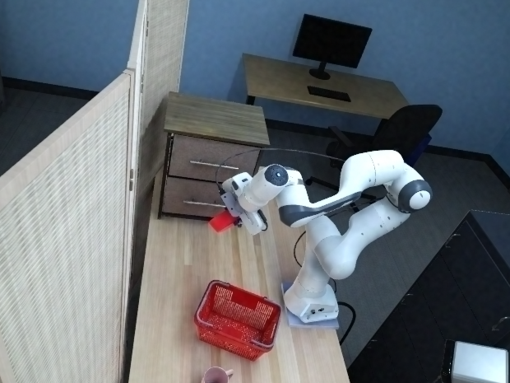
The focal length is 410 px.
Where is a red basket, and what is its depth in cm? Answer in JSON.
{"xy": [241, 294], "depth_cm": 149.0}
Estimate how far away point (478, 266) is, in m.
1.24
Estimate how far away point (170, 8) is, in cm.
154.4
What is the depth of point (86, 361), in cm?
91.1
